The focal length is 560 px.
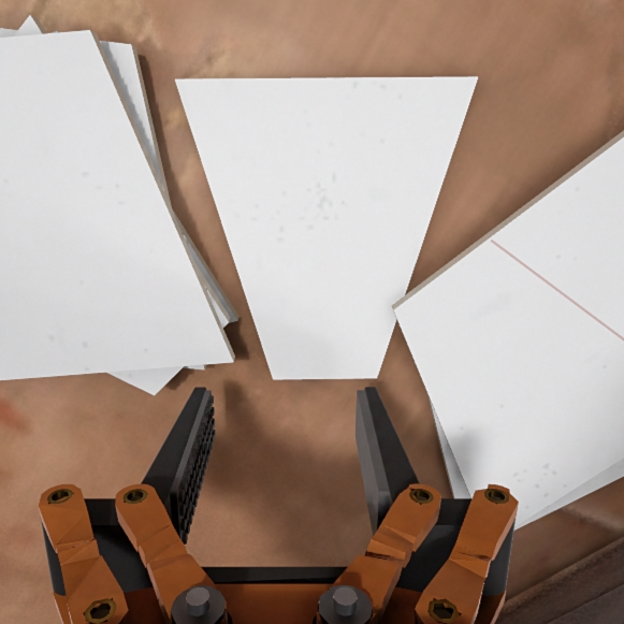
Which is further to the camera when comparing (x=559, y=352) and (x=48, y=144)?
(x=559, y=352)

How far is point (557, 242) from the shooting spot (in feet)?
0.724

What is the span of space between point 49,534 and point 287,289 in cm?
12.6

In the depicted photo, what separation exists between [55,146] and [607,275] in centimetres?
21.2

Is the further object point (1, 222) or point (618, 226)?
point (618, 226)

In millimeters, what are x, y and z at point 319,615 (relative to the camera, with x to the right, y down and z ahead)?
(1, 58, 109)

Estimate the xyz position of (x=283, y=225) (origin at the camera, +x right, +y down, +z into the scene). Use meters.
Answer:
(-0.011, -0.034, 0.221)

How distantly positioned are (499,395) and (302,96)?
0.478 ft

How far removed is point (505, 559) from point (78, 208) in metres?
0.173

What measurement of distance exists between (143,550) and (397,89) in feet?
0.563

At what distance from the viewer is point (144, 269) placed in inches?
8.10

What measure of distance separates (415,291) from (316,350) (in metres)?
0.048

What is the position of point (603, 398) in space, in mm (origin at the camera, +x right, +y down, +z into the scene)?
(124, 37, 243)

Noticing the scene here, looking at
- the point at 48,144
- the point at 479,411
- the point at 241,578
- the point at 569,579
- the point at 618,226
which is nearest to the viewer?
the point at 241,578

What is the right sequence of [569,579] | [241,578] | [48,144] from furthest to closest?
[569,579] → [48,144] → [241,578]

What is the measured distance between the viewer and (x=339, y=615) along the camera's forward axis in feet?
0.353

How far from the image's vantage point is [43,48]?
181mm

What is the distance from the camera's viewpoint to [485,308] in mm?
228

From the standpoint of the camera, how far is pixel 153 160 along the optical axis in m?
0.205

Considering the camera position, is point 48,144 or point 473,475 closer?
point 48,144

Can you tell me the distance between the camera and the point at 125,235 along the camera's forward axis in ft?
0.662

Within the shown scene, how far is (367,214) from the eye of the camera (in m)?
0.221

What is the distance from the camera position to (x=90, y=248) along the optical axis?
0.203 metres
